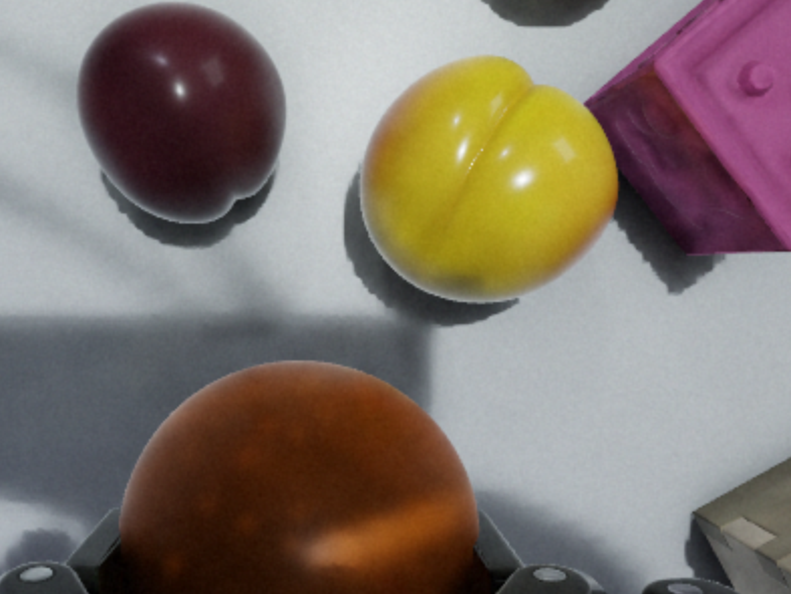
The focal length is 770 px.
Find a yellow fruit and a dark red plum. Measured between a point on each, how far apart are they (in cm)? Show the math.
Yellow fruit: at (514, 154), depth ~ 16.5 cm
Dark red plum: at (166, 63), depth ~ 17.2 cm
Difference across the image ~ 7.9 cm
Depth difference = 17.2 - 16.5 = 0.7 cm
Straight-line distance = sqrt(difference across the image**2 + depth difference**2) = sqrt(7.9**2 + 0.7**2) = 7.9 cm
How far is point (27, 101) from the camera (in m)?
0.22
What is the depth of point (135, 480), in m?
0.14
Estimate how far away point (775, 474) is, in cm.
22.9
